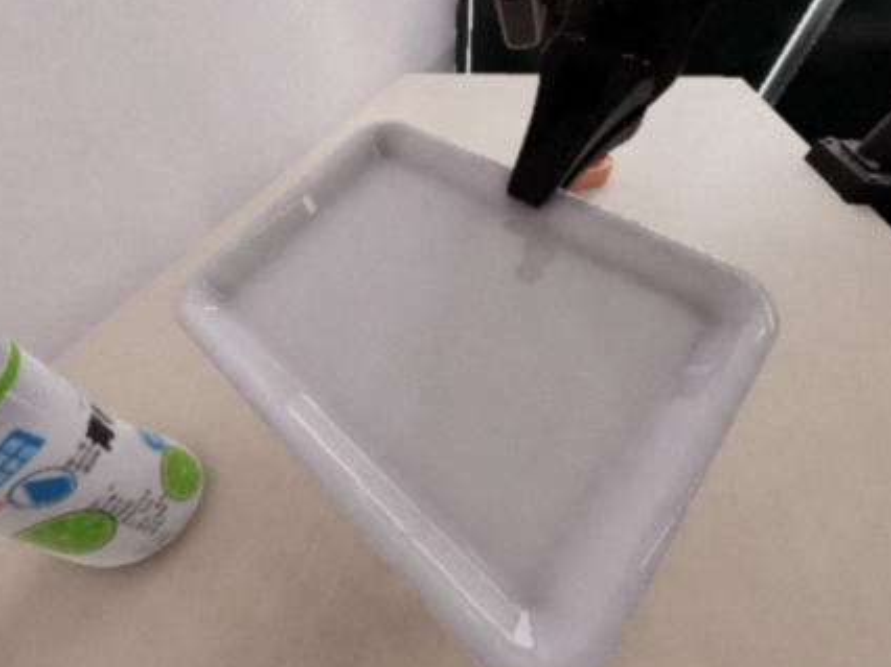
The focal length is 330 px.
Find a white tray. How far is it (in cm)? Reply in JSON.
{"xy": [528, 358], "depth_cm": 16.2}
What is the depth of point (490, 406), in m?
0.155
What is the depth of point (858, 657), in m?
0.153
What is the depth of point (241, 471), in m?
0.225
